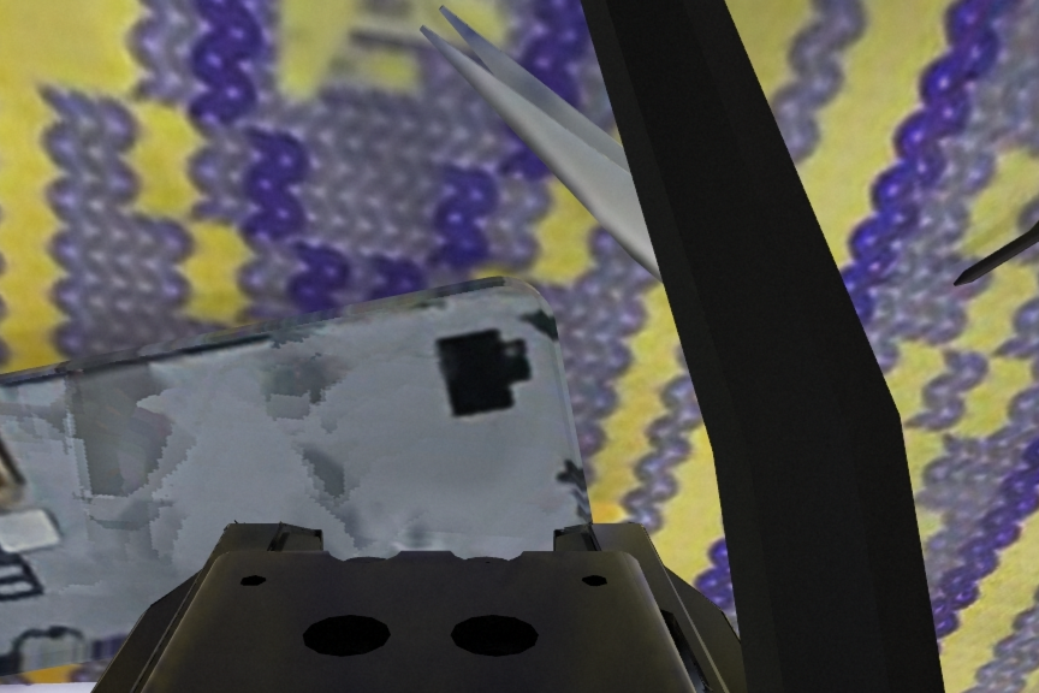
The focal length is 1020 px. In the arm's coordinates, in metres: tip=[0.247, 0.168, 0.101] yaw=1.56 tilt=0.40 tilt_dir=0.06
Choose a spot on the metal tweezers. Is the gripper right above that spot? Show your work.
Metal tweezers: pixel (527, 111)
Where the gripper would land: (435, 407)
Error right in the image ≈ 0.014 m
Error up in the image ≈ 0.061 m
Image right, in the arm's axes = (cos(yaw), sin(yaw)) = (cos(1.56), sin(1.56)) = (0.011, 1.000)
Image up, in the arm's axes = (-sin(yaw), cos(yaw)) = (-1.000, 0.011)
Move = error right * image right + error up * image up = 0.014 * (0.011, 1.000) + 0.061 * (-1.000, 0.011) = (-0.061, 0.015) m
Goal = tip + move = (0.247, 0.168) + (-0.061, 0.015) = (0.186, 0.183) m
Distance to move = sqrt((-0.061)^2 + 0.015^2) = 0.063 m
Lined up (within 0.02 m)? 0.063 >= 0.02, so no
